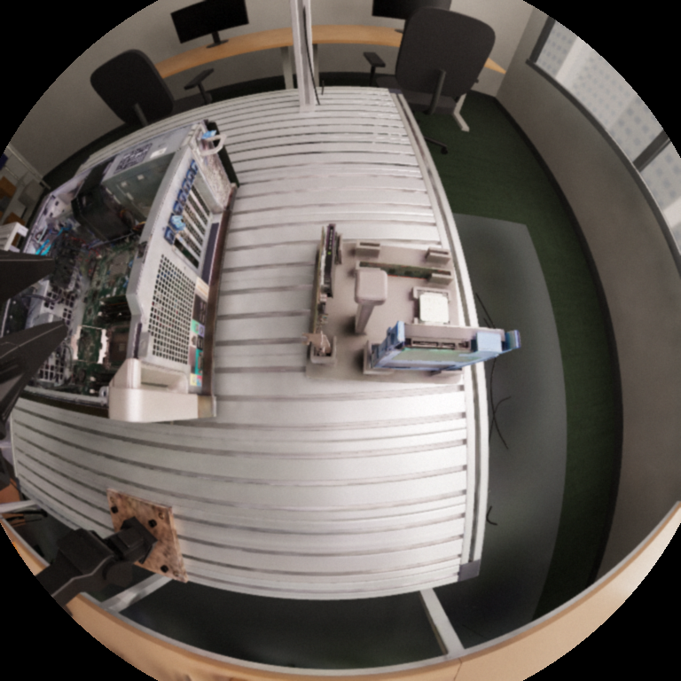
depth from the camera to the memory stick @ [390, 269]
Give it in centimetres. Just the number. 36.4
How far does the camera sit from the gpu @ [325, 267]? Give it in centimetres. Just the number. 30.0
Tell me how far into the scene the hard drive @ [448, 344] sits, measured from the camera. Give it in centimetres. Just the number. 21.3
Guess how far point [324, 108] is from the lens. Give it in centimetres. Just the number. 50.3
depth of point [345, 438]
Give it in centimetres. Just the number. 33.9
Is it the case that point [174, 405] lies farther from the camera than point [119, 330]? Nope.
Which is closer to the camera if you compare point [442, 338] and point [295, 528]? point [442, 338]
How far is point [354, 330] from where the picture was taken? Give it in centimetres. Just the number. 36.4
